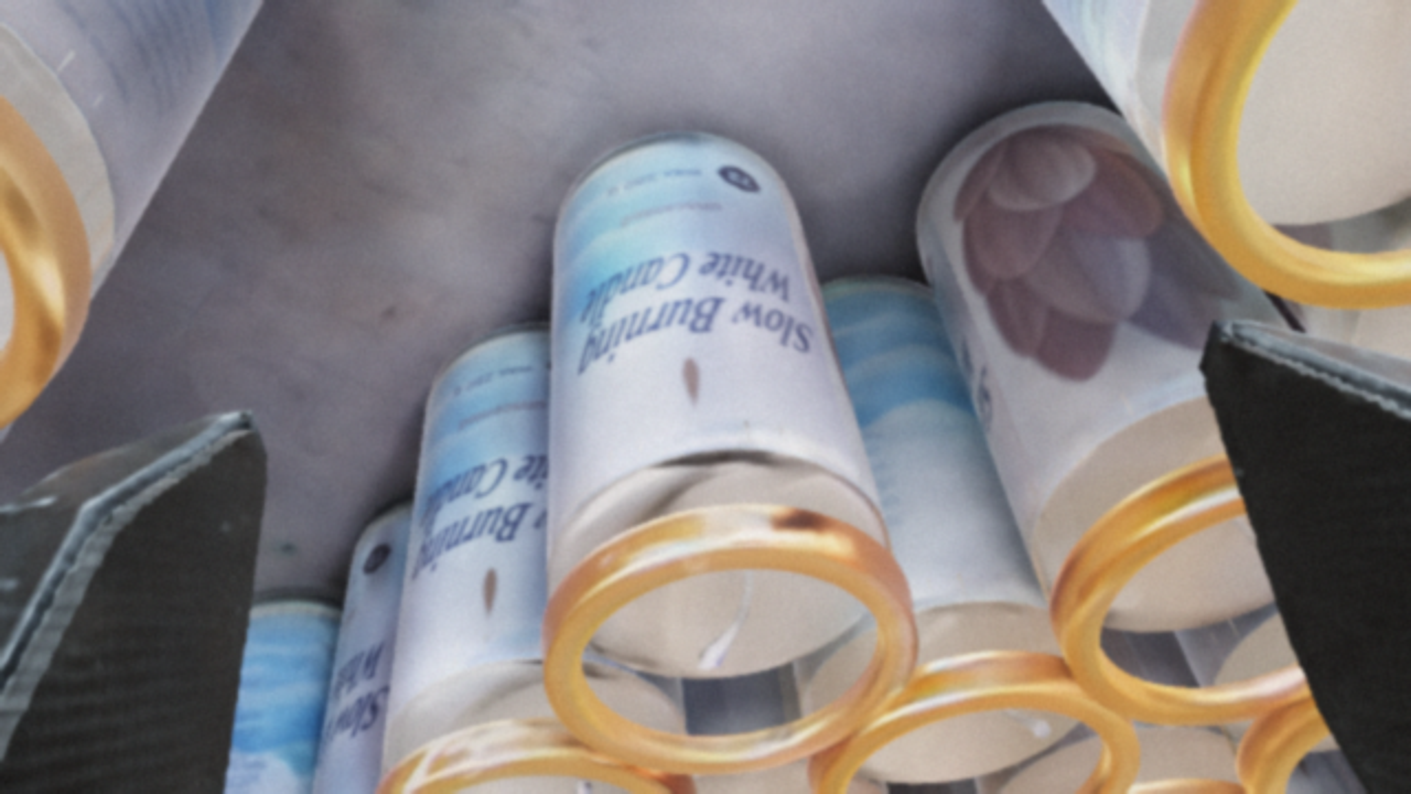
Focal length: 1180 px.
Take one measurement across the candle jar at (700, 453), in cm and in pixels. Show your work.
Physical span ≈ 6.3 cm
Edges: (549, 453), (866, 453)
Span in pixels = 866 − 549 = 317 px
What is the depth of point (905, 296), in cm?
32.6
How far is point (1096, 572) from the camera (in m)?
0.205
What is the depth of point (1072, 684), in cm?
22.9
